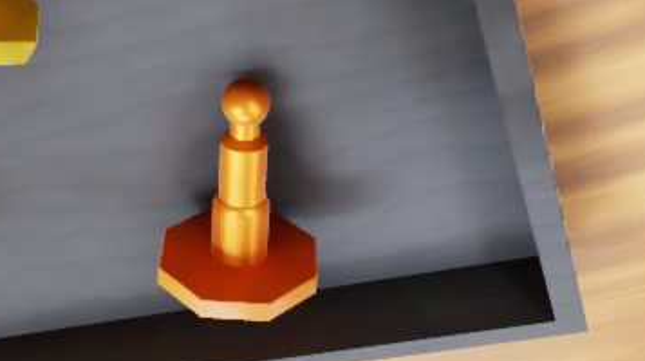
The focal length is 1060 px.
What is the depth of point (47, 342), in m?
0.171
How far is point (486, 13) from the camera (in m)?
0.109
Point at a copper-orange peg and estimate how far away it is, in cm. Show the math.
Position in the image: (228, 278)
Edges: (238, 79), (238, 319)
Apparent size = 319 - 79 = 240 px
Actual size ≈ 3.0 cm
Depth = focal length × actual size / apparent size = 1060 × 3.0 / 240 = 13.2 cm
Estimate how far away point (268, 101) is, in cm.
12.9
